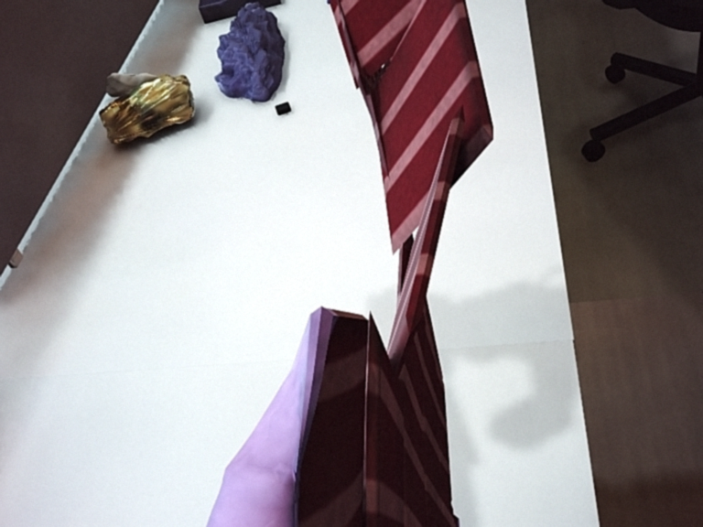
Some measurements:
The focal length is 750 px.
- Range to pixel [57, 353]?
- 85.8 centimeters
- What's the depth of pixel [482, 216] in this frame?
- 85.4 centimeters
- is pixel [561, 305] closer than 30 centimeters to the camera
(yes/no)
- No
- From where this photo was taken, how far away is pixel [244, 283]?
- 86.8 centimeters
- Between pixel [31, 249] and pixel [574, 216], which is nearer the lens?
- Pixel [31, 249]
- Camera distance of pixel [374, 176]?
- 95.2 centimeters
